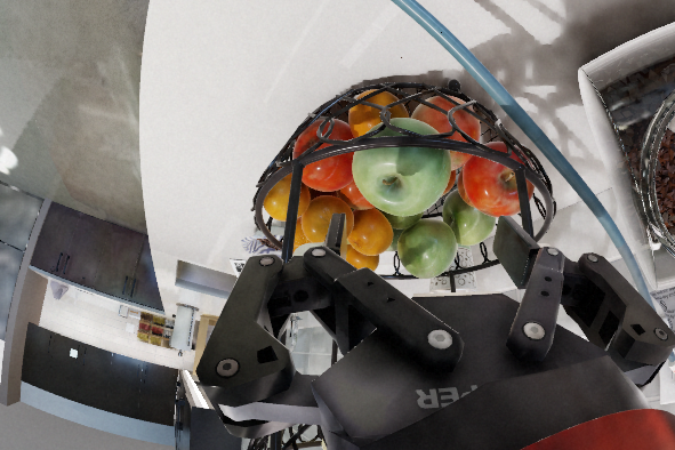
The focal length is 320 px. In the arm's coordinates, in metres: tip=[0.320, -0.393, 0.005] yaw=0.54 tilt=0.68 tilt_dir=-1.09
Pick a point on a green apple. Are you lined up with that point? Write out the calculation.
Green apple: at (427, 169)
Going straight down, the gripper lands at: (419, 147)
Offset right in the picture ≈ 0.006 m
Offset up in the picture ≈ -0.009 m
Picture right, in the arm's axes = (cos(yaw), sin(yaw)) = (cos(0.54), sin(0.54)) = (0.858, 0.514)
Picture up, in the arm's axes = (-sin(yaw), cos(yaw)) = (-0.514, 0.858)
Move = offset right × picture right + offset up × picture up = 0.006 × (0.858, 0.514) + (-0.009) × (-0.514, 0.858) = (0.010, -0.005) m
Goal = tip + move = (0.320, -0.393) + (0.010, -0.005) = (0.330, -0.398) m
Distance to move = √(0.010² + (-0.005)²) = 0.011 m
Lined up (within 0.02 m)? 0.011 < 0.02, so yes
